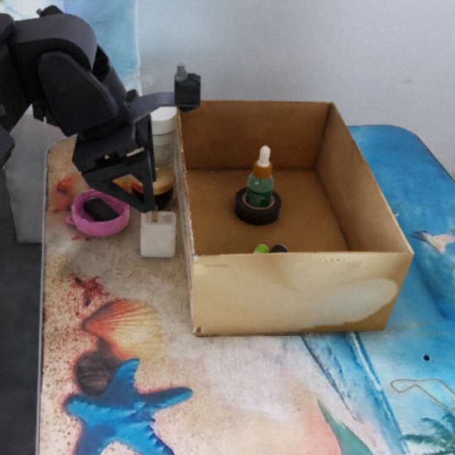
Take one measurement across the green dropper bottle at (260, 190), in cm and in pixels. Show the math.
True span: about 3.1 cm
Endpoints: (246, 189), (271, 192)
Span in pixels = sqrt((271 - 246)^2 + (192 - 189)^2) = 25 px
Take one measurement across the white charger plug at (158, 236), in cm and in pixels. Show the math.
True span: about 5.4 cm
Endpoints: (158, 211), (158, 257)
Span in pixels = 257 - 211 = 46 px
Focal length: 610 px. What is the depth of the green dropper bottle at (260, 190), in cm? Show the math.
Distance = focal length * true span / span in pixels = 610 * 3.1 / 25 = 75.6 cm
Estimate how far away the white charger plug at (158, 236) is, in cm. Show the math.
Distance = focal length * true span / span in pixels = 610 * 5.4 / 46 = 71.6 cm
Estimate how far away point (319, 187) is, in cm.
82.1
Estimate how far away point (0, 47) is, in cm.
51.8
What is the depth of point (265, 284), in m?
0.581
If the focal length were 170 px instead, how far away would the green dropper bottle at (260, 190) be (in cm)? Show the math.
Distance = focal length * true span / span in pixels = 170 * 3.1 / 25 = 21.1 cm
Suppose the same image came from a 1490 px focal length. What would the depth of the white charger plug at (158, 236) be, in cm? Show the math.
Distance = focal length * true span / span in pixels = 1490 * 5.4 / 46 = 174.9 cm
